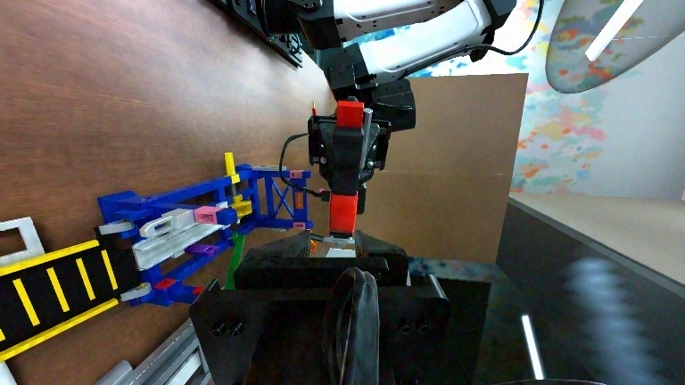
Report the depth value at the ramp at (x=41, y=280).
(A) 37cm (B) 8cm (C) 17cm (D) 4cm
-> C
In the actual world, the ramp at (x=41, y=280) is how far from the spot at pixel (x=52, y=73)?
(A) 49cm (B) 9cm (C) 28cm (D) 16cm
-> D
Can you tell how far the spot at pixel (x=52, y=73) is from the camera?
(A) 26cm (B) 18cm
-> B
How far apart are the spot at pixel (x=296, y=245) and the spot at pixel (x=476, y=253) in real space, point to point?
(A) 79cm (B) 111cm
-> B
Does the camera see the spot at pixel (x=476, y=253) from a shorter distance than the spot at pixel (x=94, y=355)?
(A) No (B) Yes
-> A
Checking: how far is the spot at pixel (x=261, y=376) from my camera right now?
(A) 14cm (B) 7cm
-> B
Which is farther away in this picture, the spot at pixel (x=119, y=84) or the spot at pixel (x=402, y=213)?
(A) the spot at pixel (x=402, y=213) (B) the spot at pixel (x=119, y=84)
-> A
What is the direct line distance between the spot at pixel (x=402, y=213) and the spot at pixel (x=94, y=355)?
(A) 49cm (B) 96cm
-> B
